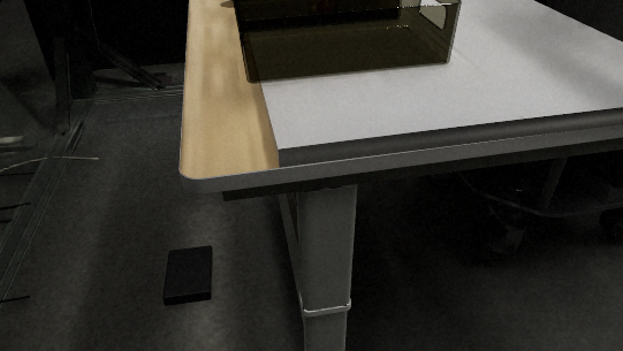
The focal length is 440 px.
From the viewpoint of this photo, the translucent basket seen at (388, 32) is 51 cm away.
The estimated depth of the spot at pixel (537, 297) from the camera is 106 cm.
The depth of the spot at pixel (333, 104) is 48 cm.
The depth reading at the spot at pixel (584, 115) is 46 cm.
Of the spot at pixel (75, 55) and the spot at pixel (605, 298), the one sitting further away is the spot at pixel (75, 55).
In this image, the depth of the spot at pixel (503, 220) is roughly 103 cm.
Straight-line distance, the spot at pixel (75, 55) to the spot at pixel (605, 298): 186 cm.
